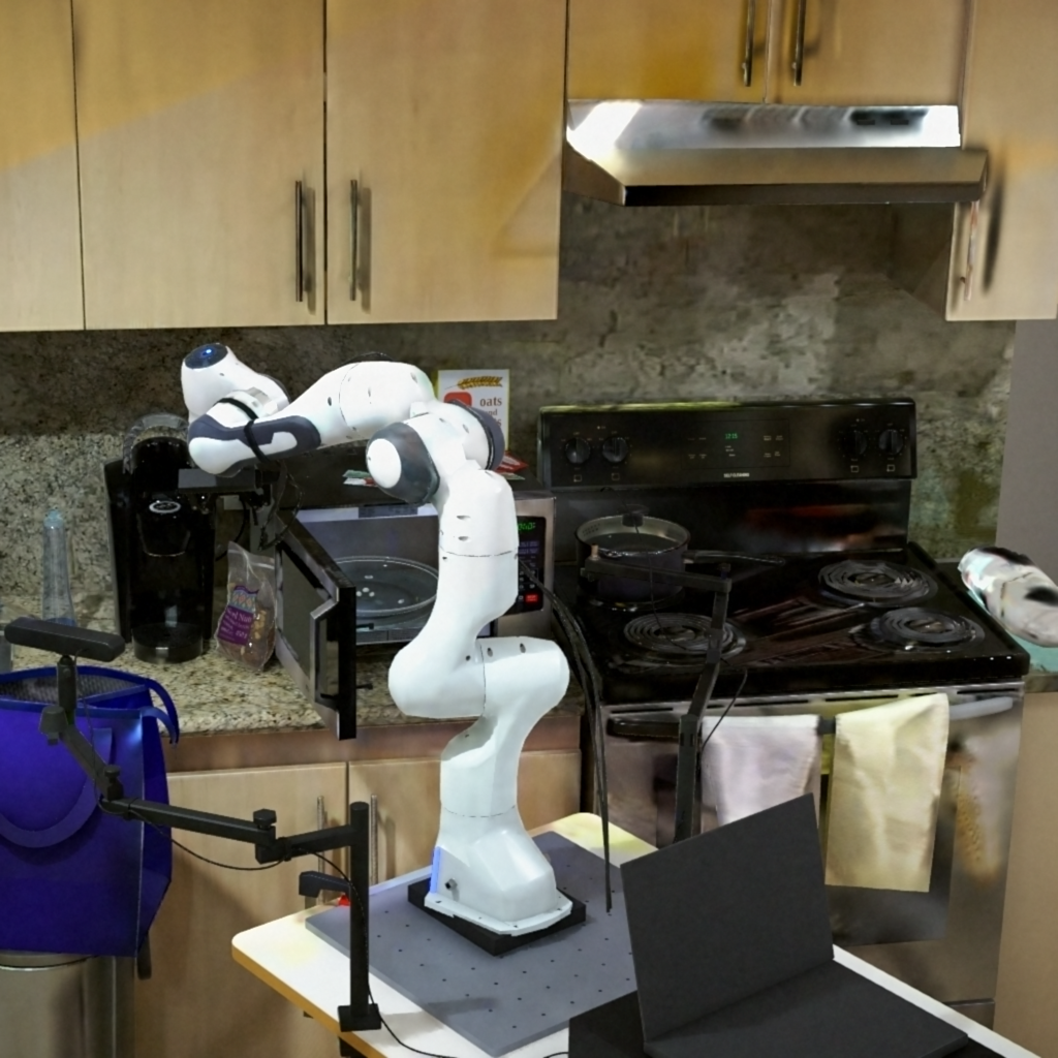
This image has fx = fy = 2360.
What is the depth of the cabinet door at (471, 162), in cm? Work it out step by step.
Actual size ~ 39.4 cm
Edges: (326, 162), (561, 162)
Size in the image = 561 - 326 = 235 px
Depth = focal length * actual size / size in the image = 2360 * 39.4 / 235 = 395.7 cm
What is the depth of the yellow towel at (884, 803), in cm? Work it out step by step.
Actual size ~ 32.3 cm
Edges: (879, 888), (891, 702)
Size in the image = sqrt((891 - 879)**2 + (888 - 702)**2) = 186 px
Depth = focal length * actual size / size in the image = 2360 * 32.3 / 186 = 409.8 cm
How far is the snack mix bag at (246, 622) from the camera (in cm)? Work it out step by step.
Actual size ~ 19.2 cm
Edges: (240, 664), (257, 556)
Size in the image = sqrt((257 - 240)**2 + (664 - 556)**2) = 109 px
Depth = focal length * actual size / size in the image = 2360 * 19.2 / 109 = 415.7 cm
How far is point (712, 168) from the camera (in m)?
3.911
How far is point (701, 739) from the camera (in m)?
3.925
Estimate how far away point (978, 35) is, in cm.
397.0
